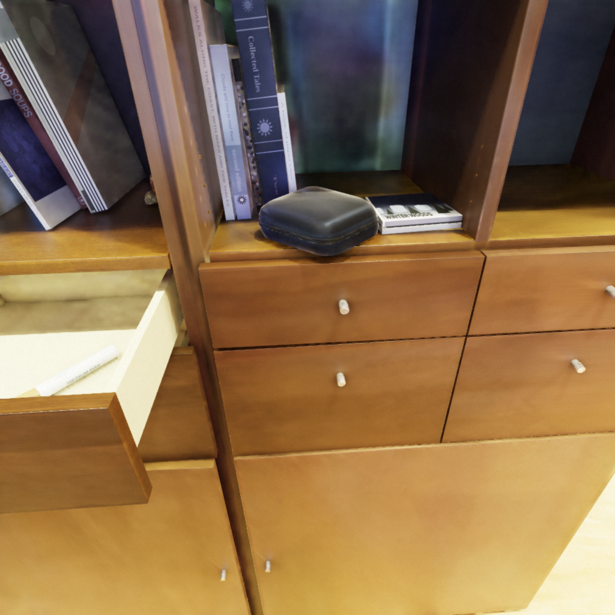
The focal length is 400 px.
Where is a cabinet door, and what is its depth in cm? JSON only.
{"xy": [501, 495], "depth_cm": 75.8}
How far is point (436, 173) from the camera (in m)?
0.601
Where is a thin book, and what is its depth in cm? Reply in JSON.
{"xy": [40, 182], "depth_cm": 54.9}
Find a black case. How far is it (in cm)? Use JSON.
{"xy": [286, 215], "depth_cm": 46.2}
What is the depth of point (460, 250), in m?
0.495
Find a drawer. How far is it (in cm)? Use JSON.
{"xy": [352, 385], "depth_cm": 58.4}
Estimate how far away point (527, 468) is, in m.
0.715
